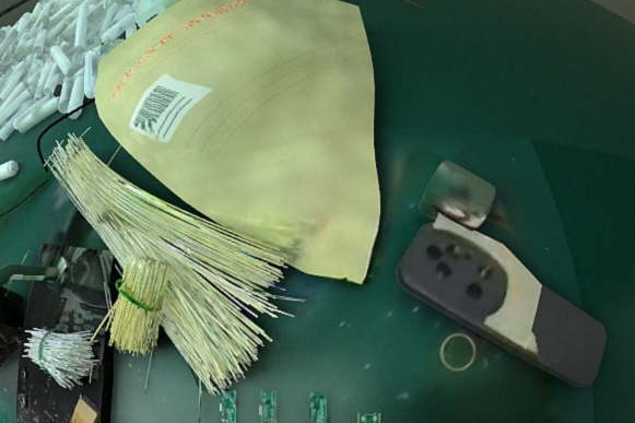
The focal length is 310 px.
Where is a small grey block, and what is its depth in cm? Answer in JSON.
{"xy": [463, 207], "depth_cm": 16.7}
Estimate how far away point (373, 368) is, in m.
0.153
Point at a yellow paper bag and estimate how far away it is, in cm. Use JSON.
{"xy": [251, 122], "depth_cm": 17.7}
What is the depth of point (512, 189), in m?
0.212
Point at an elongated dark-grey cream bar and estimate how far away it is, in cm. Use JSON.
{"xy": [567, 345], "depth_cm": 14.7}
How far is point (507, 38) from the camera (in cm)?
33.1
